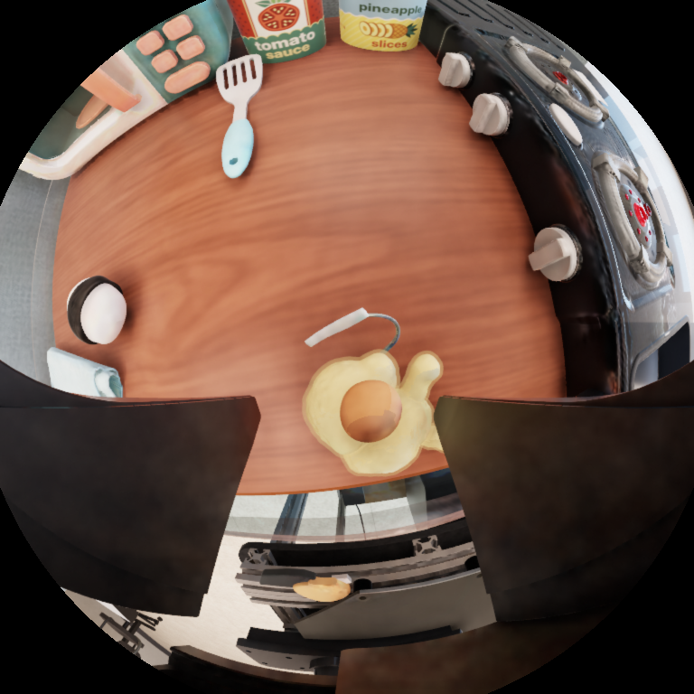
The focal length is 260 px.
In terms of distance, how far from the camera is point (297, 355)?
0.120 metres

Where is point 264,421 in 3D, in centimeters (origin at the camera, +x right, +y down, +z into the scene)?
(-4.2, 3.8, 12.3)

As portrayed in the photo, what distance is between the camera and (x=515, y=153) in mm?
95

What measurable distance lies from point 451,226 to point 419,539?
0.728 ft

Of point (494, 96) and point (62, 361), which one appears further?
point (62, 361)

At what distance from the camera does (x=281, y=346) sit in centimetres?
12.0

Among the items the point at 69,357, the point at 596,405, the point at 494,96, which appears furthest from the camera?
the point at 69,357

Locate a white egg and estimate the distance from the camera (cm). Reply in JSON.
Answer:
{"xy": [96, 302], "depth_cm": 9.1}

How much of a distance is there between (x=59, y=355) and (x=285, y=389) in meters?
0.192

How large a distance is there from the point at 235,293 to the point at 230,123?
0.121m

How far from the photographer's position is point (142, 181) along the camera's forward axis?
11.4 centimetres

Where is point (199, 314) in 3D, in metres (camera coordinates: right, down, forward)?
(-0.078, -0.017, 0.120)

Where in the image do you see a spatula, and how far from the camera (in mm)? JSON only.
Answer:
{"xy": [236, 146], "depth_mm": 103}

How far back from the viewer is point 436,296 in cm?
11.6

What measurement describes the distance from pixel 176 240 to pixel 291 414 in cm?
11.8

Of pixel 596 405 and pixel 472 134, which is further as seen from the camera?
pixel 472 134

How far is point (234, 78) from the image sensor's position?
0.350 ft

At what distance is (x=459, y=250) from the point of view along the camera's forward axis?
0.114 m

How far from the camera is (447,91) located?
105 mm
